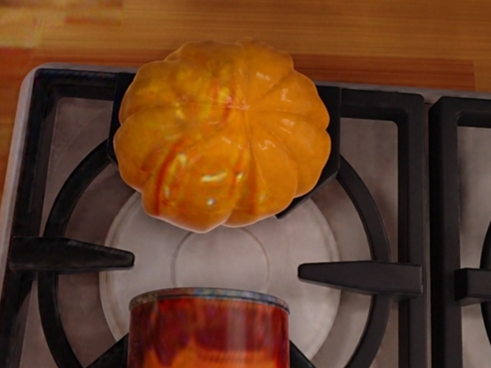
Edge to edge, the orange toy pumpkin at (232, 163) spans 6.1 cm.
